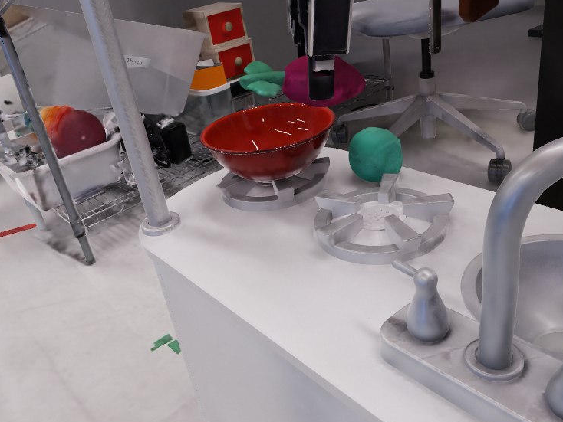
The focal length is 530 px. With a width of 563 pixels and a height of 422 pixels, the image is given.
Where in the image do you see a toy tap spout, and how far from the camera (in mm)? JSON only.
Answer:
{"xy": [498, 271], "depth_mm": 291}

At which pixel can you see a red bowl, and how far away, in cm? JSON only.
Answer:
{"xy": [294, 147], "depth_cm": 55.5}

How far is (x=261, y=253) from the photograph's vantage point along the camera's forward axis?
0.522 meters

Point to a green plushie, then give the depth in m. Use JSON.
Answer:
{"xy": [379, 155], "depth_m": 0.589}

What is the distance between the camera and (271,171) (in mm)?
573

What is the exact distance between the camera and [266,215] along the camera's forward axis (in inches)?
23.16

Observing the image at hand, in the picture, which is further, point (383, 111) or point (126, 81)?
point (383, 111)

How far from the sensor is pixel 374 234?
0.501m

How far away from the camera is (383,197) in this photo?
54.0 cm

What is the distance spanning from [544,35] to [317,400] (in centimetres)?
54.2

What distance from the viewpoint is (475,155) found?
1.648 meters

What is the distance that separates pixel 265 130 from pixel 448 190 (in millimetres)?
243

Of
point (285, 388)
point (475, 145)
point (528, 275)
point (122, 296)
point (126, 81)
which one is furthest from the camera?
point (475, 145)

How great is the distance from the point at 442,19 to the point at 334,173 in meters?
0.865

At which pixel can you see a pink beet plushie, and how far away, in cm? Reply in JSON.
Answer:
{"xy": [296, 90], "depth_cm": 47.0}

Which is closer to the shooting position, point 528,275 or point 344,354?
point 344,354

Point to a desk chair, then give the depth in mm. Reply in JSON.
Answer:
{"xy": [379, 14], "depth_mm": 1425}

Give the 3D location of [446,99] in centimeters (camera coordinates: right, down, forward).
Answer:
(51.7, -35.2, 166.9)

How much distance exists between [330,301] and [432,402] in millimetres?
127

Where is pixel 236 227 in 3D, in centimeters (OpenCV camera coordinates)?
(-4.9, 1.8, 57.4)

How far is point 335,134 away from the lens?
1862 mm

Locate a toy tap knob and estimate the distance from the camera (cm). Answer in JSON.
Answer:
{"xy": [426, 312], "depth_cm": 35.0}

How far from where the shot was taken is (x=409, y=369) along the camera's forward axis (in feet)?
1.169
